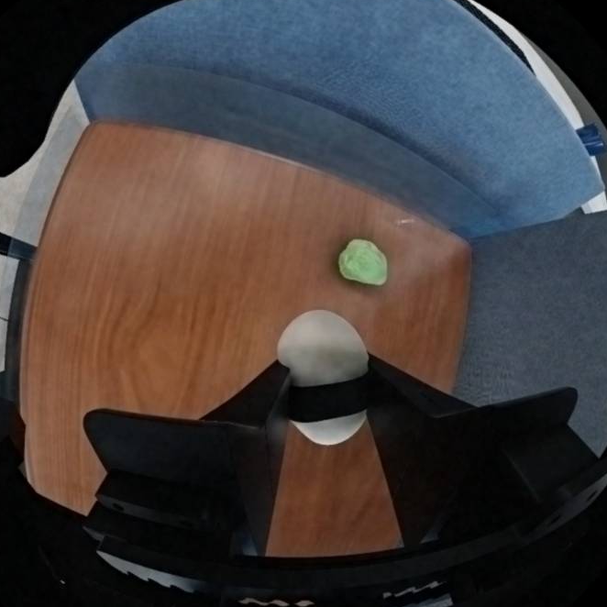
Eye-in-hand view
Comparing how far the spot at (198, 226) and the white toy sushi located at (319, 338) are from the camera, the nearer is the white toy sushi located at (319, 338).
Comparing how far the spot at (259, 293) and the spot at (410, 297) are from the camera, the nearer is the spot at (259, 293).
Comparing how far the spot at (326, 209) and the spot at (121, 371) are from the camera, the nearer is the spot at (121, 371).
